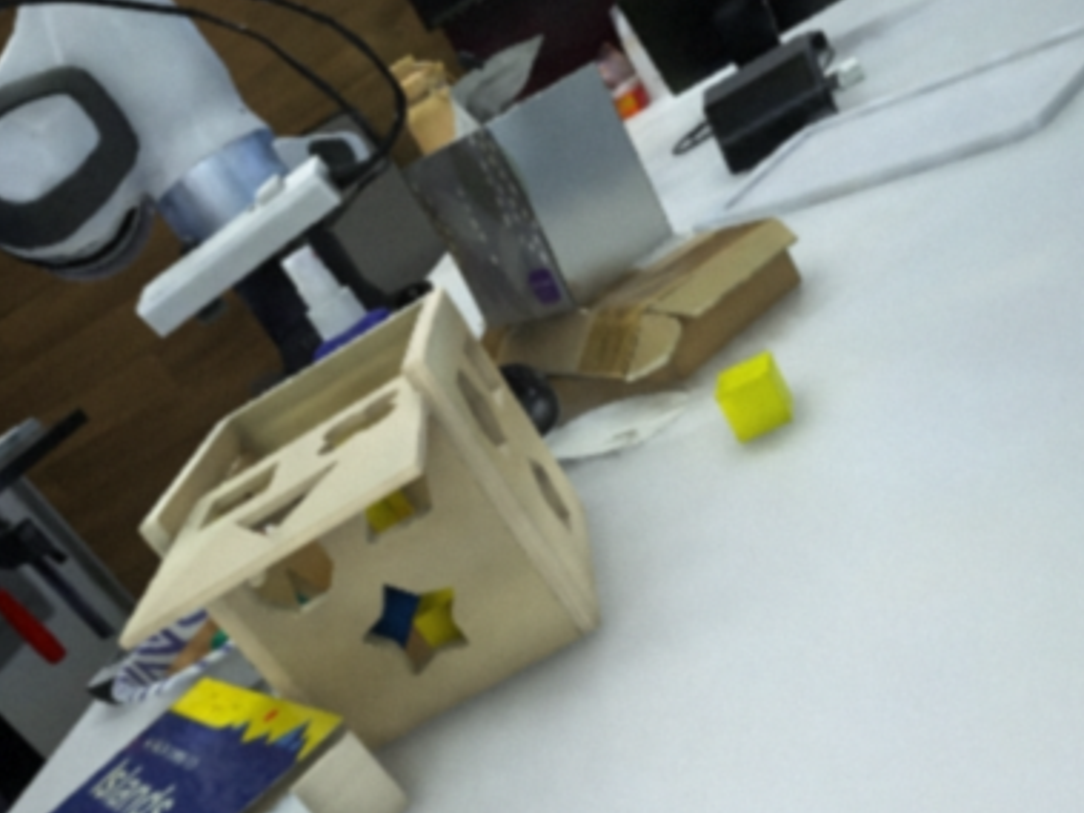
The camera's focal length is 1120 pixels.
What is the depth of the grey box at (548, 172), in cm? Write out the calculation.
Real size ≈ 15.0 cm
Opposite edges: (440, 234), (626, 129)
Size in the image = √((626 − 440)² + (234 − 129)²) = 214 px
Depth = focal length × real size / size in the image = 1120 × 15.0 / 214 = 78.5 cm
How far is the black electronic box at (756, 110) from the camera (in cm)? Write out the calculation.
Real size ≈ 11.5 cm
Opposite edges: (715, 135), (823, 72)
Size in the image = √((823 − 715)² + (135 − 72)²) = 125 px
Depth = focal length × real size / size in the image = 1120 × 11.5 / 125 = 103.0 cm
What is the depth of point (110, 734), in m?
0.734
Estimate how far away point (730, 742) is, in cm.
38.3
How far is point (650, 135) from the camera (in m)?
1.643
